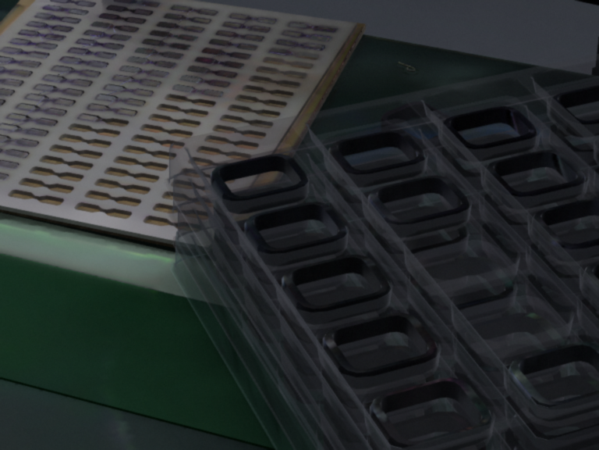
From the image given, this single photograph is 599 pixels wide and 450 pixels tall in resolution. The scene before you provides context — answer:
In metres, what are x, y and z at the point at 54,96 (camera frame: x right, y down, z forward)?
(-0.169, -0.089, 1.147)

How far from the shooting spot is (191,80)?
116.5 cm

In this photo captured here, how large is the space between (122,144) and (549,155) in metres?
0.297

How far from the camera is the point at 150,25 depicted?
1.237 meters

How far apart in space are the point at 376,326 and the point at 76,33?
0.494 metres

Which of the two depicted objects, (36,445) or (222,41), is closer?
(36,445)

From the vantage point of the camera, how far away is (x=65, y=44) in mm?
1213

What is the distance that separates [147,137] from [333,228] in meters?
0.247

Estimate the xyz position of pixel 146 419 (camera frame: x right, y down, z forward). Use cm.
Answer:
(-8.1, 10.2, 87.3)

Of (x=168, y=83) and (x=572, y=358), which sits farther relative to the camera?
(x=168, y=83)

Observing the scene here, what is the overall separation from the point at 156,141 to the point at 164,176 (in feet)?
0.154

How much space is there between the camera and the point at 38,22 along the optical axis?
1243 mm

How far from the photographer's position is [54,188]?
1.052 metres

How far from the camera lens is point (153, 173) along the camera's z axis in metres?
1.061

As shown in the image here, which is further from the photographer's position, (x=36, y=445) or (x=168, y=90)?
(x=168, y=90)

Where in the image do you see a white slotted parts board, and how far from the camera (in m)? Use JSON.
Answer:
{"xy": [101, 158], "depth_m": 1.076}

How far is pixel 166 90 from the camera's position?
1.153m

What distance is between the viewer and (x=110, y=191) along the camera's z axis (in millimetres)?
1043
